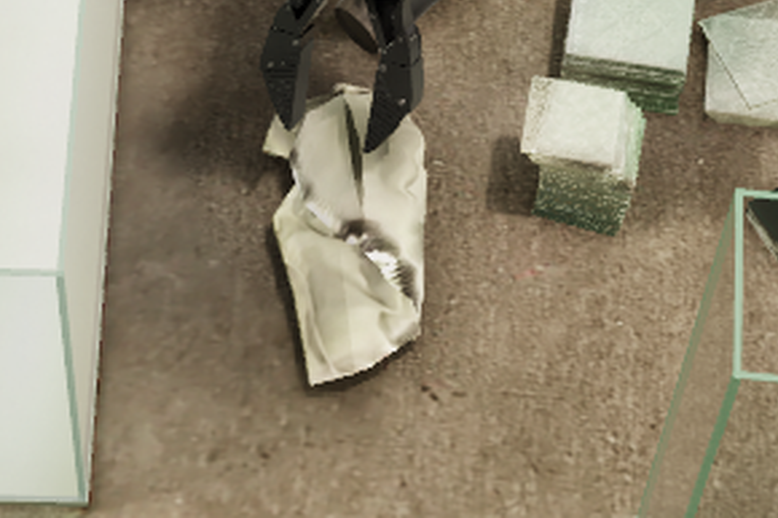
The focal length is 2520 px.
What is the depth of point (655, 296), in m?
1.862
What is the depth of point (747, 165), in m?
1.936
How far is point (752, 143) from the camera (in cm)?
194.8
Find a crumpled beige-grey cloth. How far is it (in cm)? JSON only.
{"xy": [355, 307], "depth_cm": 179.7}
